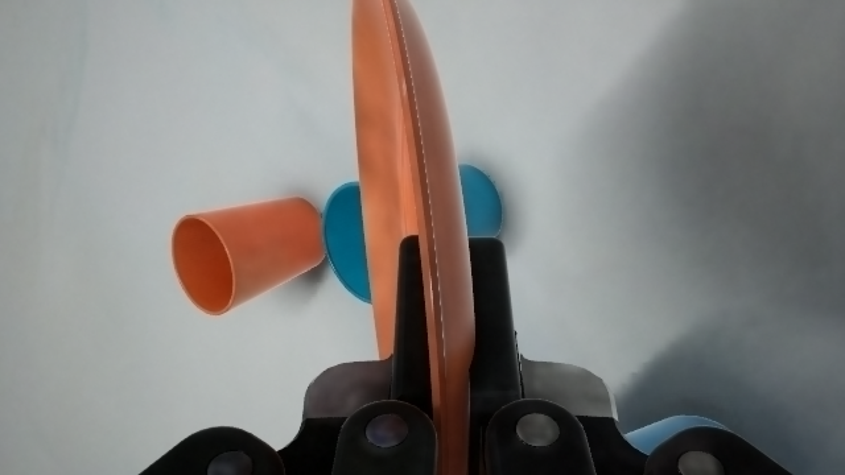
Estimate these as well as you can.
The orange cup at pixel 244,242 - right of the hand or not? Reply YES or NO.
NO.
